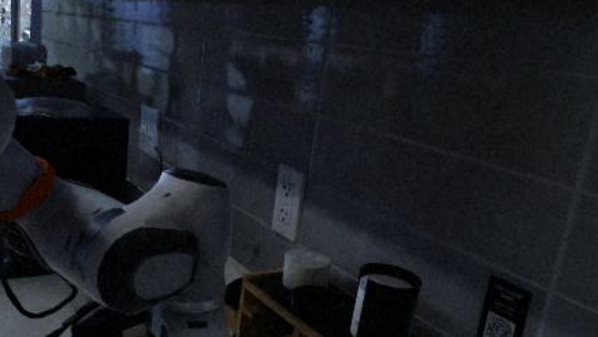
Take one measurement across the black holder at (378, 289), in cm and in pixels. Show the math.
Actual span: about 6.5 cm
Opposite edges: (353, 304), (413, 319)
Apparent span = sqrt((413 - 353)^2 + (319 - 304)^2) = 62 px
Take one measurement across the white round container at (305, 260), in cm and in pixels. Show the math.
Actual span: about 6.1 cm
Opposite edges: (283, 269), (329, 269)
Apparent span = 329 - 283 = 46 px
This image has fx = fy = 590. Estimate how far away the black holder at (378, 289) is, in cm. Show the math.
Depth = focal length * actual span / apparent span = 590 * 6.5 / 62 = 61.9 cm
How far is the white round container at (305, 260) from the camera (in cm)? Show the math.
Depth = focal length * actual span / apparent span = 590 * 6.1 / 46 = 78.2 cm
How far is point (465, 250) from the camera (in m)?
0.66
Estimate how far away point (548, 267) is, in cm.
57.8
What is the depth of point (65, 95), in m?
1.74
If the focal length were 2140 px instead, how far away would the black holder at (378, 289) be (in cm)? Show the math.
Depth = focal length * actual span / apparent span = 2140 * 6.5 / 62 = 224.4 cm
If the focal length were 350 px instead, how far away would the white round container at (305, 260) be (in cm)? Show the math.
Depth = focal length * actual span / apparent span = 350 * 6.1 / 46 = 46.4 cm
